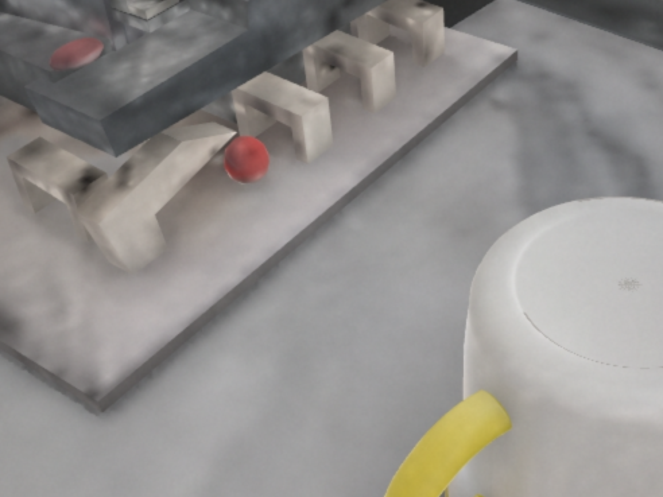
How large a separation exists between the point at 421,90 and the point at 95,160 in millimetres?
157

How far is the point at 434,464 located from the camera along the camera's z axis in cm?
26.5

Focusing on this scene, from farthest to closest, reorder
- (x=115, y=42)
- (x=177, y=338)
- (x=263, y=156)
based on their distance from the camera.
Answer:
1. (x=263, y=156)
2. (x=115, y=42)
3. (x=177, y=338)

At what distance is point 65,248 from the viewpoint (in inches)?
17.25

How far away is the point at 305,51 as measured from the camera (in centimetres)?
50.1

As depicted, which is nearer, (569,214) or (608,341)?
(608,341)

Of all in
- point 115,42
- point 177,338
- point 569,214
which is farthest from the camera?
point 115,42

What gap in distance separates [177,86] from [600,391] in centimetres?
22.7

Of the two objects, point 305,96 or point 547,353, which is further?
point 305,96

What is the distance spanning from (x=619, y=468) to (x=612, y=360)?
2.7 cm

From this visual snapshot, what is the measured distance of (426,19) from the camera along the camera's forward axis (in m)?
0.507

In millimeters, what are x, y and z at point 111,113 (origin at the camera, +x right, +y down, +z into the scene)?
(-81, -50, 389)

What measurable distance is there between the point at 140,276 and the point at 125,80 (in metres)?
0.077

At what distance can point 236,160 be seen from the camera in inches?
17.59

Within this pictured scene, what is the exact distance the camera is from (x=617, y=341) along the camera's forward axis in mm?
257

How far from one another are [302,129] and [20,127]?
0.486 ft

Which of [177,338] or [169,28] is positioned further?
[169,28]

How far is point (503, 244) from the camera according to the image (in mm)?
289

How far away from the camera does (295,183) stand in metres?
0.457

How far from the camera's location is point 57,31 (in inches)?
16.93

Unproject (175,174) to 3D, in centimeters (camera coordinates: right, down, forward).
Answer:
(-6.2, -2.9, 41.9)

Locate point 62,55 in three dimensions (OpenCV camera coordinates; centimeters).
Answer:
(-10.2, -7.4, 40.5)

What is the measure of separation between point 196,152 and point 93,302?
71 mm
